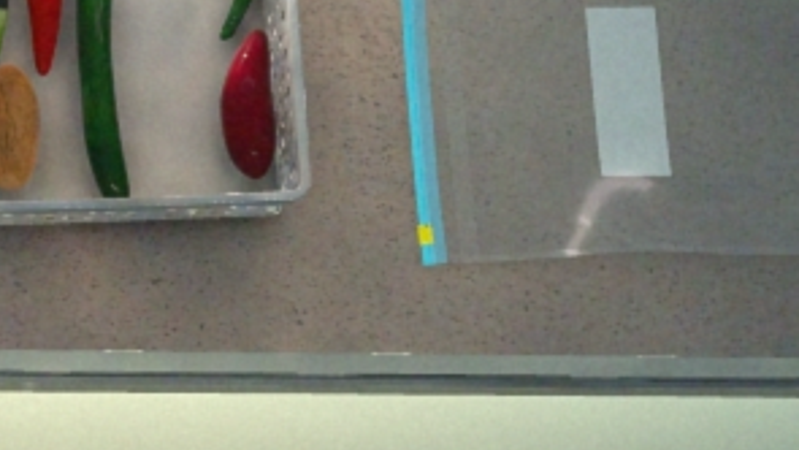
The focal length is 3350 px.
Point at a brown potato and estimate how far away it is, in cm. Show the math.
Location: (14, 158)
Edge pixels: (6, 65), (6, 189)
Size in the image = 189 - 65 = 124 px
Physical size ≈ 9.2 cm
Depth = focal length × physical size / size in the image = 3350 × 9.2 / 124 = 248.5 cm
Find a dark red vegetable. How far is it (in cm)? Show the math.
Location: (247, 109)
Edge pixels: (247, 35), (247, 178)
Size in the image = 178 - 35 = 143 px
Physical size ≈ 11.0 cm
Depth = focal length × physical size / size in the image = 3350 × 11.0 / 143 = 257.7 cm
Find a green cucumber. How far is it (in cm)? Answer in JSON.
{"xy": [93, 88], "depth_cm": 246.6}
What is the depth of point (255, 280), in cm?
246.7
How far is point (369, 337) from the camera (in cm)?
246.0
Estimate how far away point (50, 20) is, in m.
2.49
